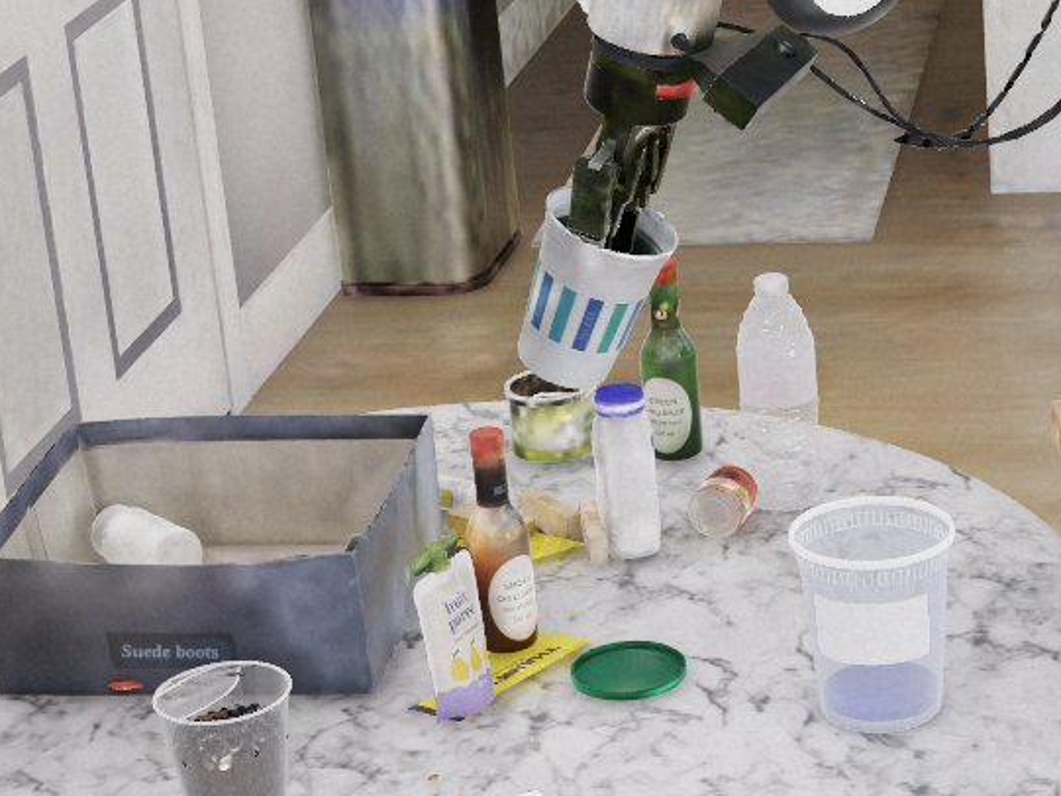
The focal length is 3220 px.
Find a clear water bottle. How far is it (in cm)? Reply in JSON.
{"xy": [769, 398], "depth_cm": 262.3}
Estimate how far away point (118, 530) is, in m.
2.65
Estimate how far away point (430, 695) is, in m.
2.42
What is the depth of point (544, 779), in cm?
227.6
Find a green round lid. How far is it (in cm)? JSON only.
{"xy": [603, 663], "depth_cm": 242.6}
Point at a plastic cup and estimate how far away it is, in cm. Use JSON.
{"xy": [869, 638], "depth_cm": 225.2}
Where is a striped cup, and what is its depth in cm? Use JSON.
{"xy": [587, 293], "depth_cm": 227.6}
